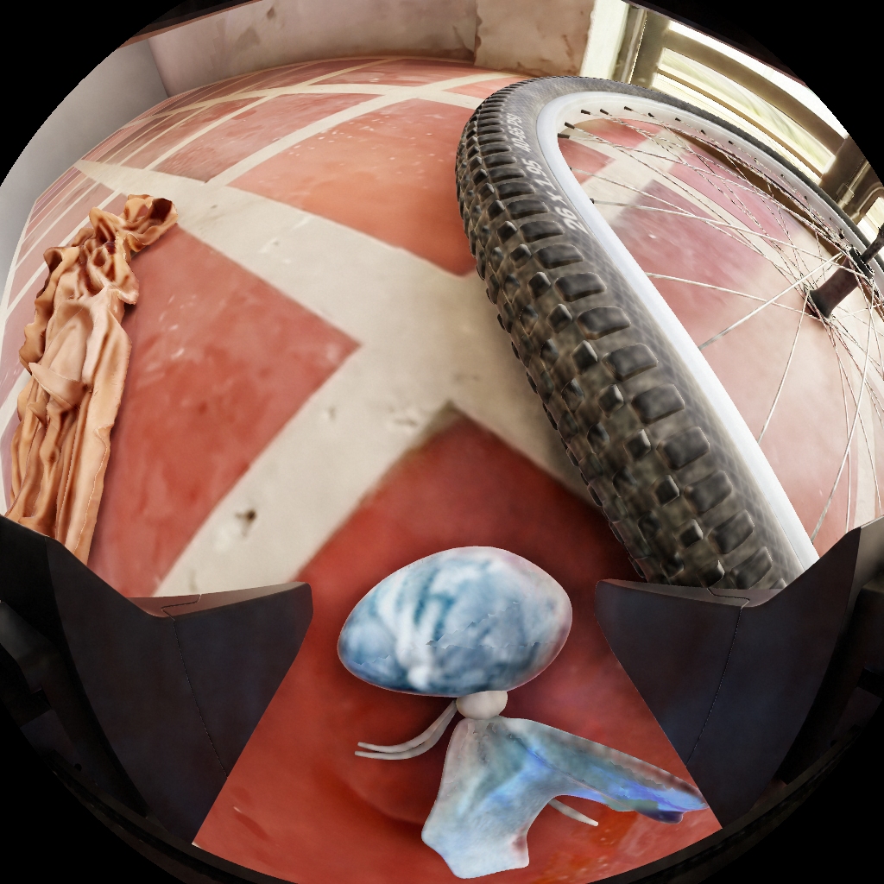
Question: Where does the spot at pixel (465, 396) sit laterally compared with the fingertips in cm?
Answer: Right 0.5 centimeters

Question: Vertical misalignment, gripper frame, to the orange brown rag seen at (59, 408): how much and which way in cm?
Answer: Up 6.3 centimeters

Question: So how far away from us is the orange brown rag seen at (59, 408) in this picture in cm?
Answer: 10.5 centimeters

Question: Sideways, where's the orange brown rag seen at (59, 408) compared to the fingertips in cm?
Answer: Left 20.4 centimeters

Question: my fingertips and the spot at pixel (384, 129): how far apart in cm?
Answer: 35.8 centimeters

Question: L/R offset to the spot at pixel (287, 551) from the tips in cm?
Answer: Left 5.6 centimeters

